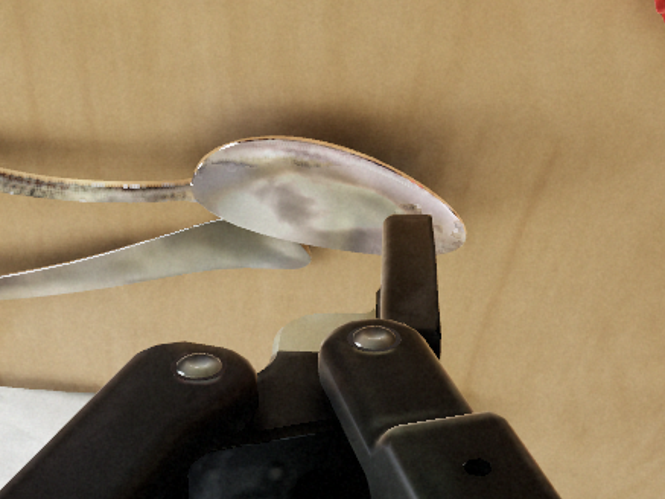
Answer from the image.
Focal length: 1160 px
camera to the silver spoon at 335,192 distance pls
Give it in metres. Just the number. 0.289
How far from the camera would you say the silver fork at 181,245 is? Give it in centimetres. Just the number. 32.5
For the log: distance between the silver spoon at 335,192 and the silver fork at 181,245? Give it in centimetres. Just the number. 5.7
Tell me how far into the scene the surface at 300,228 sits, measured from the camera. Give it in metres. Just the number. 0.298
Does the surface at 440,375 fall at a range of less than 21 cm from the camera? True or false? true
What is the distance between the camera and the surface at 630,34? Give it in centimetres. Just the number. 23.0
